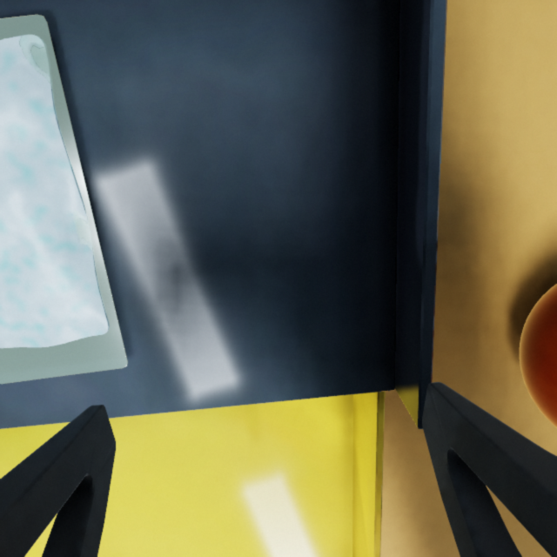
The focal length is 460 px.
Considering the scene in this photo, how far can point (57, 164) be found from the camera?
0.422ft

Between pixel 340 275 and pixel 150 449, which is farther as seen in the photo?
pixel 150 449

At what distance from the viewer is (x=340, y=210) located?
0.14 metres

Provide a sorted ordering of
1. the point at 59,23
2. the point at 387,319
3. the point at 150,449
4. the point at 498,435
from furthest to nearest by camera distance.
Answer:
the point at 150,449, the point at 387,319, the point at 59,23, the point at 498,435

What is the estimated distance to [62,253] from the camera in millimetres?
134

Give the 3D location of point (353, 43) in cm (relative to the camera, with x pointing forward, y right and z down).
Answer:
(12.9, 2.1, -6.6)

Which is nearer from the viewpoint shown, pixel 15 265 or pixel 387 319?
pixel 15 265

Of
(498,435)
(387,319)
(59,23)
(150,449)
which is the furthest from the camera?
(150,449)

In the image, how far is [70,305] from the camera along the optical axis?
0.14 m

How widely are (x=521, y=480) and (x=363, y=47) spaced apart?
114 millimetres

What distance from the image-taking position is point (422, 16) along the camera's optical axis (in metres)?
0.11

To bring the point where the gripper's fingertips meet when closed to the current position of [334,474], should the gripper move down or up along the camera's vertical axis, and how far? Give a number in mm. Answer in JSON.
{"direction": "down", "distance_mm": 70}

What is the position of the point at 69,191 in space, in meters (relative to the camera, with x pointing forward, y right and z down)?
(0.131, -0.060, -0.025)

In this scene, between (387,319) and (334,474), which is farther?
(334,474)

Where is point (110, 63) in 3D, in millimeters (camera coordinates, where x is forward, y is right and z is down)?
(127, -46, -60)

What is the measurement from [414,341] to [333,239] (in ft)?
0.13

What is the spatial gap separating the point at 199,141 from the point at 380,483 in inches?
5.90

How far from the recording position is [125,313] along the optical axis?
0.15 metres

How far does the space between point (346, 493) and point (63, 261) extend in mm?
189

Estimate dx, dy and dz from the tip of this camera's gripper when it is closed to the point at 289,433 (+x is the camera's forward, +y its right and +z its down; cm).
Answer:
(11.9, 0.8, 4.5)

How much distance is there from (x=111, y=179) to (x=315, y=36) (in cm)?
7.2

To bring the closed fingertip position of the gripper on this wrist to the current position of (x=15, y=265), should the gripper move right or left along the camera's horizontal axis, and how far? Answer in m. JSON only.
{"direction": "left", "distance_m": 0.074}

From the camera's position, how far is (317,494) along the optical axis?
241mm

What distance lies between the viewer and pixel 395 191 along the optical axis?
14.2 centimetres

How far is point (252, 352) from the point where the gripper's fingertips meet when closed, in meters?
0.05

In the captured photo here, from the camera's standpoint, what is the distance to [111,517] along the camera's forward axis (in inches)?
9.35

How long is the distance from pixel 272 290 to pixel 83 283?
0.06 m
